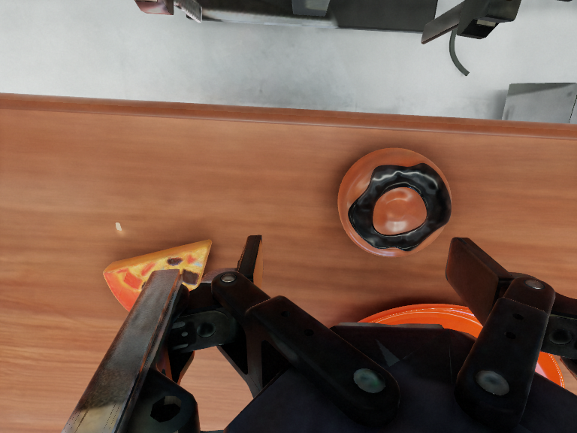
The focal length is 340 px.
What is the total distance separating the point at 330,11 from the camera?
2.588 feet

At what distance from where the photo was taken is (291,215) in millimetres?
210

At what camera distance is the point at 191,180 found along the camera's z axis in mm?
204

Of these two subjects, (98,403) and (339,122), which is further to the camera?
(339,122)

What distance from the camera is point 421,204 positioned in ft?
0.584

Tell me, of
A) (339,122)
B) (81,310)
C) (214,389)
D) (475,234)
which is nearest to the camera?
(339,122)

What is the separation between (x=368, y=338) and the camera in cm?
9.0

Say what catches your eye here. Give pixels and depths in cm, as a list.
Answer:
- doughnut toy (388,222): 18.4 cm

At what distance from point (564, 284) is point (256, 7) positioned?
0.818 metres

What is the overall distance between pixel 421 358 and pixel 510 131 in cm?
16.1

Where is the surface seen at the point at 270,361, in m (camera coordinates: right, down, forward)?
(-0.005, 0.040, 0.094)

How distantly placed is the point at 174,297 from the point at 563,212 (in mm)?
224

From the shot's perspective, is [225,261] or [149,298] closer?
[149,298]

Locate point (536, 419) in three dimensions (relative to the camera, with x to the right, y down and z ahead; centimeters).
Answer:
(4.9, 4.0, 6.7)

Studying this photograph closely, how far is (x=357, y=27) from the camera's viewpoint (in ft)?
2.621

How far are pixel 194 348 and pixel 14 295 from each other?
0.207 meters

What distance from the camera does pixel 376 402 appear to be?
0.064 metres

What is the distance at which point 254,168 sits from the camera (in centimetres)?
20.0
